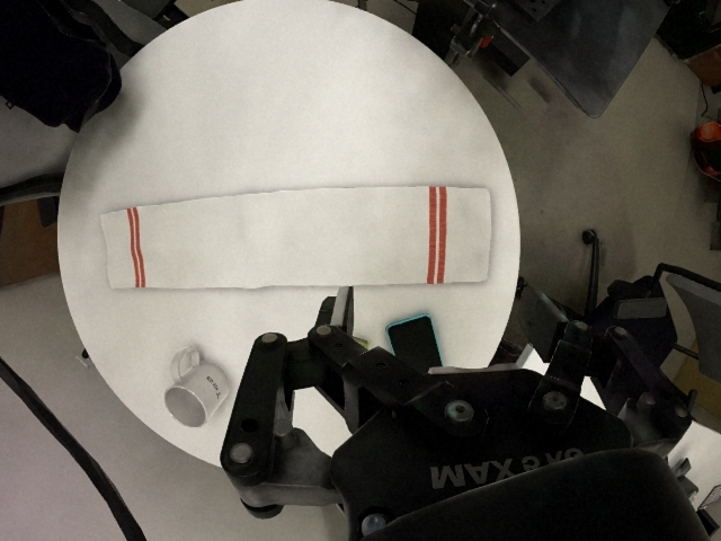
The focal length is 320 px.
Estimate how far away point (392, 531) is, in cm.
3.9
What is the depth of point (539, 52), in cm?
28.9
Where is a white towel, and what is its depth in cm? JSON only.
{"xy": [303, 234], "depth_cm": 46.1}
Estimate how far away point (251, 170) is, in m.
0.45
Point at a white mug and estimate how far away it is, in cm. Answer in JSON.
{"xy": [193, 398], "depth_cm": 49.6}
